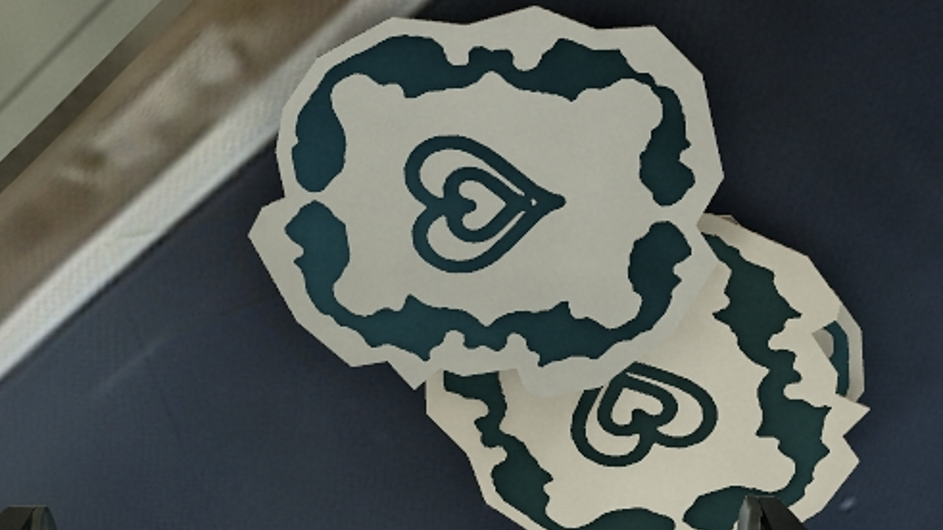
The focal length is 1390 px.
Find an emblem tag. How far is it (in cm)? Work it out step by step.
Position in the image: (529, 150)
Endpoints: (282, 186), (702, 211)
Size in pixels = √((702 - 282)² + (211 - 186)²) = 421 px
Real size ≈ 5.3 cm
Distance from the camera = focal length · real size / size in pixels = 1390 · 5.3 / 421 = 17.5 cm
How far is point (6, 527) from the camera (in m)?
0.134
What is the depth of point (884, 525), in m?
0.211
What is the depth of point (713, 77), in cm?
17.1
